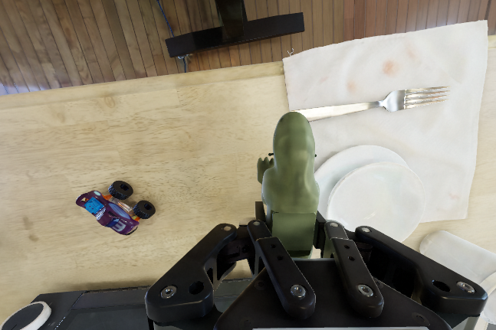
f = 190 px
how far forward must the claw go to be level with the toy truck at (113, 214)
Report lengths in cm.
8 cm
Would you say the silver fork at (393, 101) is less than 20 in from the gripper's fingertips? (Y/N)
Y
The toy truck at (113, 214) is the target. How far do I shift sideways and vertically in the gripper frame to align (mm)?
203 mm to the left, 35 mm down
